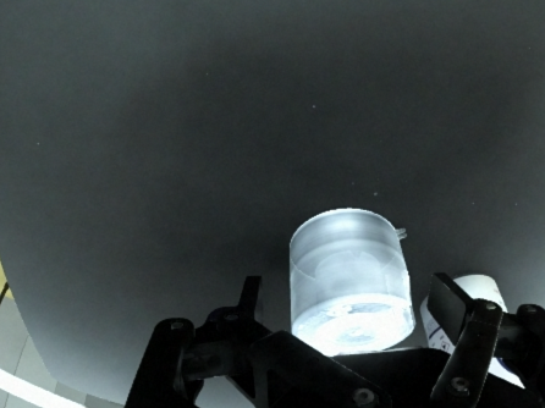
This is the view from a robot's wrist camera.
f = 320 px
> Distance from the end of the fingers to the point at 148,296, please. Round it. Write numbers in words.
fourteen centimetres
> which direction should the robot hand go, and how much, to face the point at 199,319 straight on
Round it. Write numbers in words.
ten centimetres left and five centimetres down
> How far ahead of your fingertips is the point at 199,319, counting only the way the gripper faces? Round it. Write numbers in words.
five centimetres
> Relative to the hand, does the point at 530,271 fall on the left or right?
right
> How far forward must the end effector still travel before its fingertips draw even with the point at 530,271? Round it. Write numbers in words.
two centimetres
